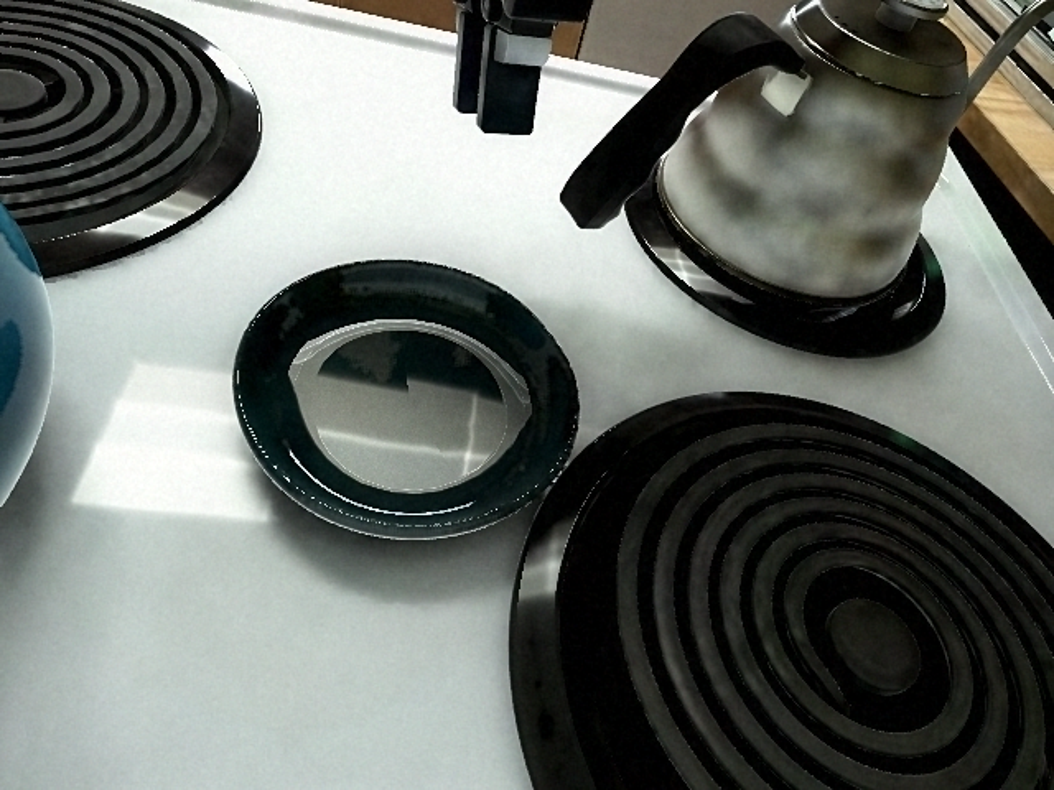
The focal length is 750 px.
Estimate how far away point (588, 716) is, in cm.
23.7
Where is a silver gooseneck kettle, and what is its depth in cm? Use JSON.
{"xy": [769, 165], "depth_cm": 34.6}
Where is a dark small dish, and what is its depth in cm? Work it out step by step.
Pixel: (407, 385)
Endpoints: (233, 399), (579, 399)
Span in pixels = 579 - 233 = 346 px
Physical span ≈ 12.6 cm
Distance from the camera = focal length · physical span / span in pixels = 750 · 12.6 / 346 = 27.3 cm
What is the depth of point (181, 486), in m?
0.257
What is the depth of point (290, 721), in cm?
21.7
